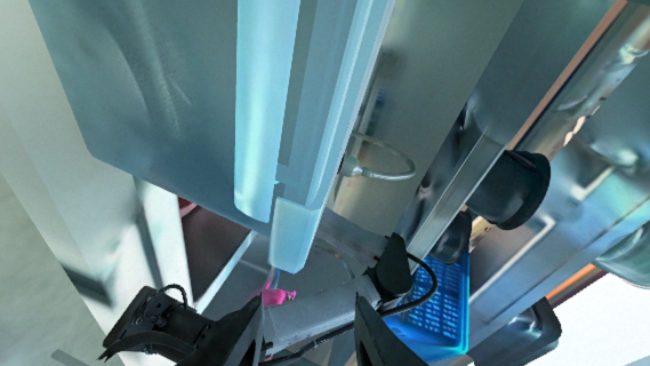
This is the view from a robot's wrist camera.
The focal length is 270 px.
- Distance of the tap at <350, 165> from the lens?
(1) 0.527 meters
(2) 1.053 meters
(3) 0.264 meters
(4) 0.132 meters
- (1) 0.527 meters
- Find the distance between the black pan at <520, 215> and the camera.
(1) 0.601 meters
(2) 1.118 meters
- (1) 0.601 meters
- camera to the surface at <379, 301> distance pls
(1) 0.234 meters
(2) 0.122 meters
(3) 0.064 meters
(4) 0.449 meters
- (4) 0.449 meters
